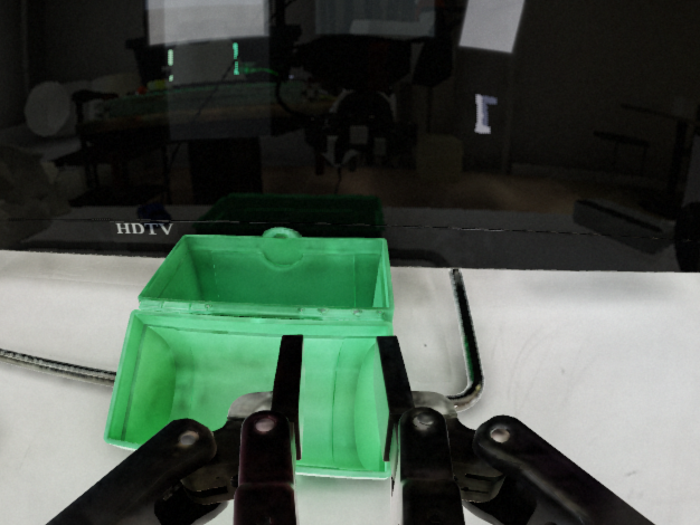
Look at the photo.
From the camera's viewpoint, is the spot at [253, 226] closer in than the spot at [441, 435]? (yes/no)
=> No
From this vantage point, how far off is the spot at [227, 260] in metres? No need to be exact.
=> 0.28
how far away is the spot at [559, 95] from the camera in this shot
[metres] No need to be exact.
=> 0.23
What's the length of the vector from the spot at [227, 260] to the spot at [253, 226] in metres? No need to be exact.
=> 0.03
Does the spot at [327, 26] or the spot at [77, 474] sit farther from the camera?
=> spot at [327, 26]
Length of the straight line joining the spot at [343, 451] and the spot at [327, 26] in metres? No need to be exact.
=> 0.23
